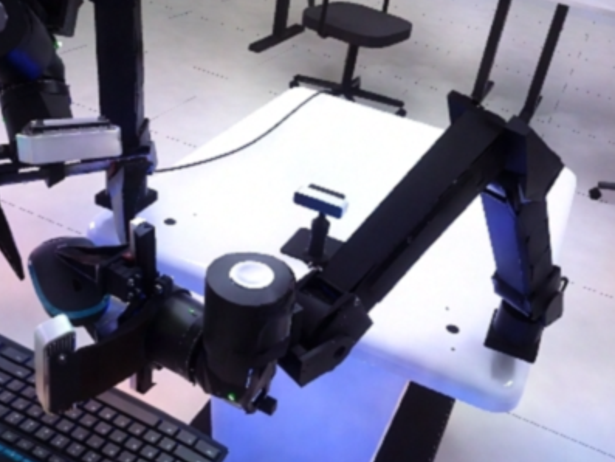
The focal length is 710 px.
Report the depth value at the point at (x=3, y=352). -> approximately 0.828 metres
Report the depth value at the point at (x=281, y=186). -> approximately 1.269 metres
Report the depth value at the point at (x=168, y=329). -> approximately 0.528 metres
